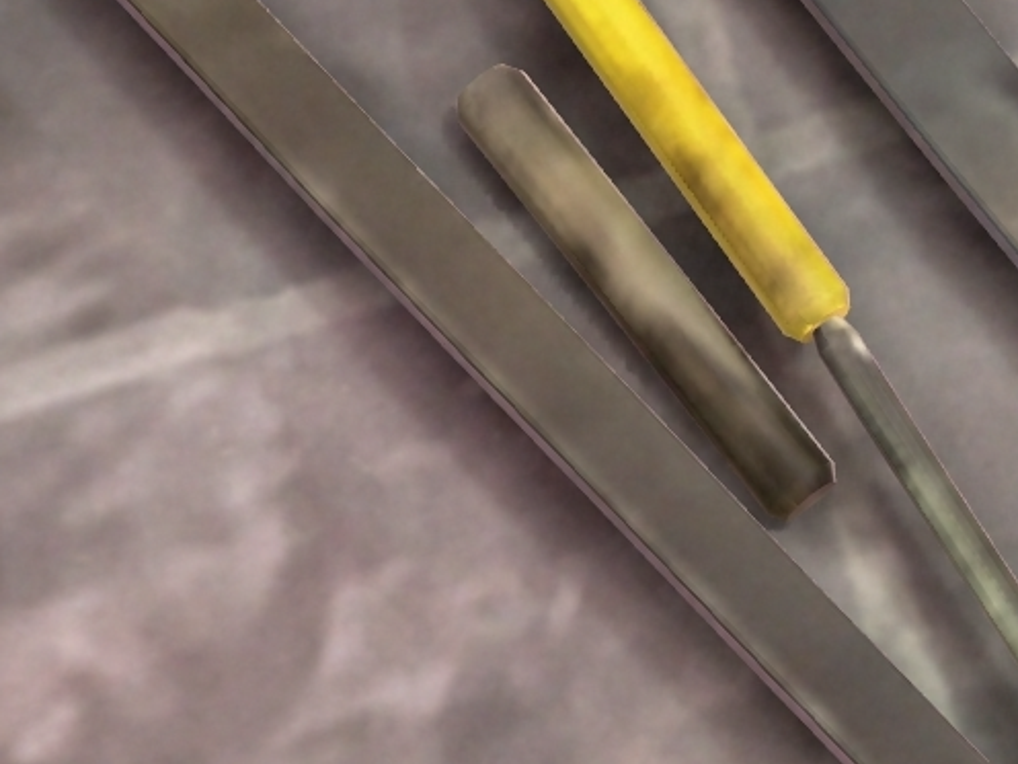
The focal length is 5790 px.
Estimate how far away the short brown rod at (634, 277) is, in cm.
81.3
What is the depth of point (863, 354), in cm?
78.7
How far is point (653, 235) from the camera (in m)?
0.804
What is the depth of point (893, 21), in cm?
80.1
